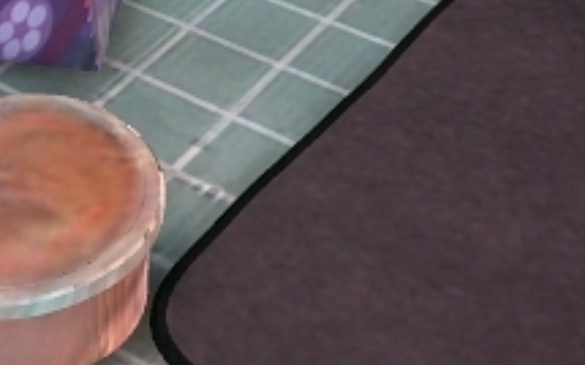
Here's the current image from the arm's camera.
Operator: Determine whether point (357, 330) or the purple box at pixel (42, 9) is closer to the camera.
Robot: point (357, 330)
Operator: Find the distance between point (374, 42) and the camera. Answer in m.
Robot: 0.426 m
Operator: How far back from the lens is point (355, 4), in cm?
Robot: 44.6 cm
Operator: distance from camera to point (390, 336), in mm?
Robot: 305 mm
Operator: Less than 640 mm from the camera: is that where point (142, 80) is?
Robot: yes
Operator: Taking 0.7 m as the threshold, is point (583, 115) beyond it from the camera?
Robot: no
